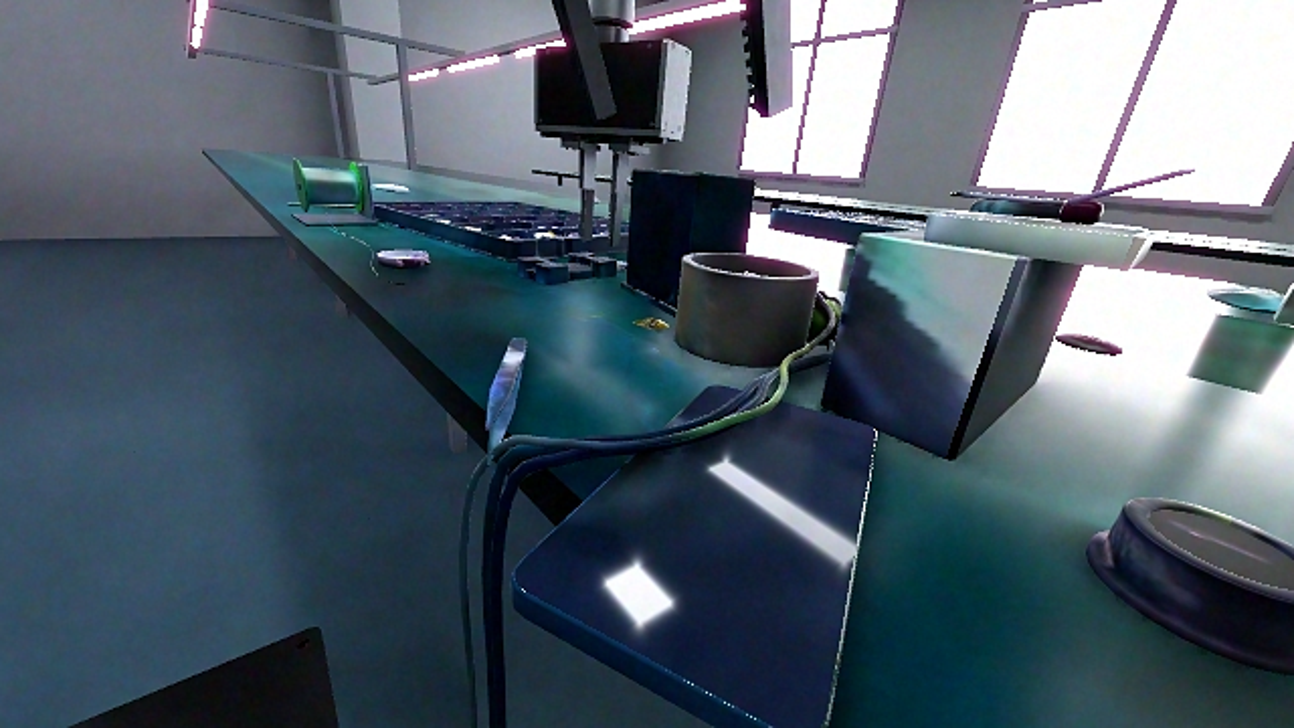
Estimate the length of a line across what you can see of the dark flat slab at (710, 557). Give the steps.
Actual size: about 8.2 cm
Endpoints: (552, 530), (852, 582)
Size in the image = sqrt((852 - 552)^2 + (582 - 530)^2) = 304 px
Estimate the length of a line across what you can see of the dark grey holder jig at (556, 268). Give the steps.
Actual size: about 9.7 cm
Endpoints: (517, 272), (616, 264)
Size in the image = sqrt((616 - 517)^2 + (272 - 264)^2) = 99 px
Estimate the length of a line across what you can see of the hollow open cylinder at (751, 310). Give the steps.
Actual size: about 8.1 cm
Endpoints: (677, 301), (810, 318)
Size in the image = sqrt((810 - 677)^2 + (318 - 301)^2) = 134 px
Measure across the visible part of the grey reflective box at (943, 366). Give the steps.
Actual size: about 8.6 cm
Endpoints: (925, 450), (971, 248)
Size in the image = sqrt((971 - 925)^2 + (450 - 248)^2) = 207 px
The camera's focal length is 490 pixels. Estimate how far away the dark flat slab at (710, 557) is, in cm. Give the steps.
Distance from the camera = focal length * actual size / size in the image = 490 * 8.2 / 304 = 13.2 cm
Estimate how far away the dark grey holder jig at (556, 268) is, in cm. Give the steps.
Distance from the camera = focal length * actual size / size in the image = 490 * 9.7 / 99 = 48.0 cm
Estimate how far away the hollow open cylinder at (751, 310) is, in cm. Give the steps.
Distance from the camera = focal length * actual size / size in the image = 490 * 8.1 / 134 = 29.6 cm
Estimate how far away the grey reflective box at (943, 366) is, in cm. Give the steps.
Distance from the camera = focal length * actual size / size in the image = 490 * 8.6 / 207 = 20.4 cm
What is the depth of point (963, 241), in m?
0.192
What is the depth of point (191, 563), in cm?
104.6
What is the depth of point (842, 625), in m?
0.116
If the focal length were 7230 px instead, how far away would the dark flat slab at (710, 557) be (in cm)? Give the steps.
Distance from the camera = focal length * actual size / size in the image = 7230 * 8.2 / 304 = 195.0 cm
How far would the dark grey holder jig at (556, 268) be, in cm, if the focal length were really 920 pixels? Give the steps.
Distance from the camera = focal length * actual size / size in the image = 920 * 9.7 / 99 = 90.1 cm
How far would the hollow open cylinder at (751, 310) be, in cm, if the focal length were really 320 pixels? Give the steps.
Distance from the camera = focal length * actual size / size in the image = 320 * 8.1 / 134 = 19.3 cm
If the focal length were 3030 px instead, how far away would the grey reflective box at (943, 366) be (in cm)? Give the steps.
Distance from the camera = focal length * actual size / size in the image = 3030 * 8.6 / 207 = 125.9 cm
